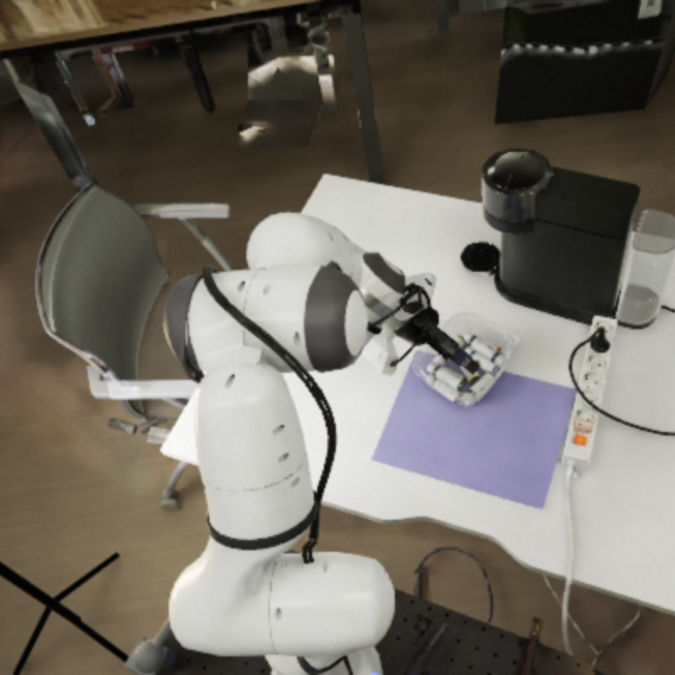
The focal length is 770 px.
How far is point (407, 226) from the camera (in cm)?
178.8
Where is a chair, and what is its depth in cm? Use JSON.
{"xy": [100, 265], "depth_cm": 182.7}
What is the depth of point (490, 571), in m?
2.045
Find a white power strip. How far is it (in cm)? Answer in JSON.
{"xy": [581, 442], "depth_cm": 138.8}
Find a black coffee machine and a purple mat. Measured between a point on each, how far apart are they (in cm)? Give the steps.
Black coffee machine: pixel (550, 211), depth ~ 141.5 cm
Purple mat: pixel (488, 436), depth ~ 144.9 cm
Offset in the image plane ~ 42.9 cm
Depth offset = 144.9 - 141.5 = 3.4 cm
Distance = sqrt(offset in the image plane**2 + depth offset**2) = sqrt(42.9**2 + 3.4**2) = 43.0 cm
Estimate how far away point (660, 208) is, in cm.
275.2
